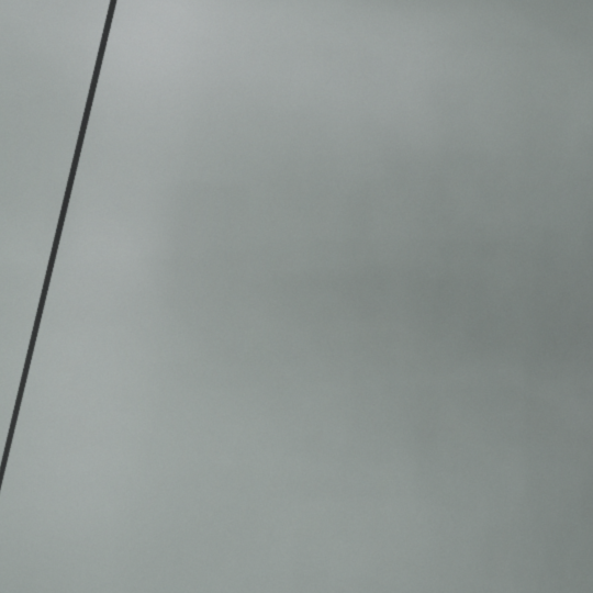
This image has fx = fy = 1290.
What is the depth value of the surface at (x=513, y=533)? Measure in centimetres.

It's 54.8 cm away.

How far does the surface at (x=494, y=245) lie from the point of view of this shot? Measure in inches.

Maybe 19.9 in.

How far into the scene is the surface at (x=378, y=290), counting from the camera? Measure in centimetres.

Estimated at 51.5 cm.

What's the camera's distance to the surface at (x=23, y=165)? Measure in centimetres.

I'd say 50.3 cm.

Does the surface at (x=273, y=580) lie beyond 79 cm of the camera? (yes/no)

No

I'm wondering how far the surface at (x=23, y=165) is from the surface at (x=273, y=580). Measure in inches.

~8.1 in

